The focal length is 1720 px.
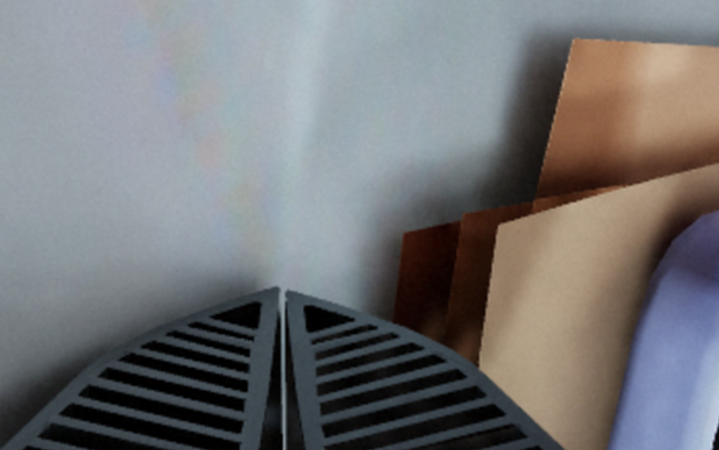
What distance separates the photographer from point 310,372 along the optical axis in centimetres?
14.1

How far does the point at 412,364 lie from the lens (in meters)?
0.14

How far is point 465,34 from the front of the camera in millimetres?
165

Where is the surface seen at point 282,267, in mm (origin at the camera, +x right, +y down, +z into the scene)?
(-7, 4, 158)

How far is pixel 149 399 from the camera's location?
13.7 cm

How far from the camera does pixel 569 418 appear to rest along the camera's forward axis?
174 mm

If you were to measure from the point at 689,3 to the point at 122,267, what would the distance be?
0.249 ft

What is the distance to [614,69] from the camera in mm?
175

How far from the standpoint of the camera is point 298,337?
0.15 m

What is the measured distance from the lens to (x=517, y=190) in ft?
0.58

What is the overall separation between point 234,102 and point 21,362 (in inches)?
1.12

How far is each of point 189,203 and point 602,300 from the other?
4.7 cm

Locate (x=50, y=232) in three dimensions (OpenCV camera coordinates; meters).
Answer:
(-0.025, 0.001, 0.138)

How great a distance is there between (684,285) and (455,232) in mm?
23

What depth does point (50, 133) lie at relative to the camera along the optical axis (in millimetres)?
135

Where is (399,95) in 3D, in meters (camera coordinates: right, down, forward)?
(0.004, -0.012, 0.161)
